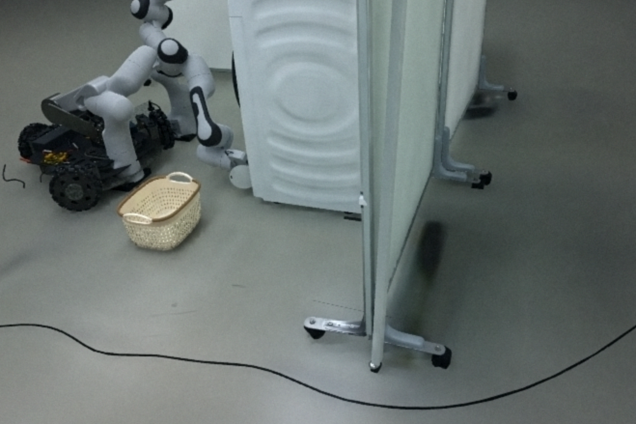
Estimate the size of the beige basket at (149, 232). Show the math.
Physical size ≈ 32.4 cm
Edges: (132, 241), (194, 178)
Size in the image = √((194 − 132)² + (241 − 178)²) = 88 px
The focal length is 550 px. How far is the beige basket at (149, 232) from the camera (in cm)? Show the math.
Distance from the camera = focal length × physical size / size in the image = 550 × 32.4 / 88 = 202.5 cm
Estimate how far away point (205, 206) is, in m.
2.184
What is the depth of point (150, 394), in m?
1.409
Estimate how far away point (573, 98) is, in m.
2.896
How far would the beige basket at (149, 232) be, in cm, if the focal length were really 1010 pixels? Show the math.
Distance from the camera = focal length × physical size / size in the image = 1010 × 32.4 / 88 = 371.9 cm
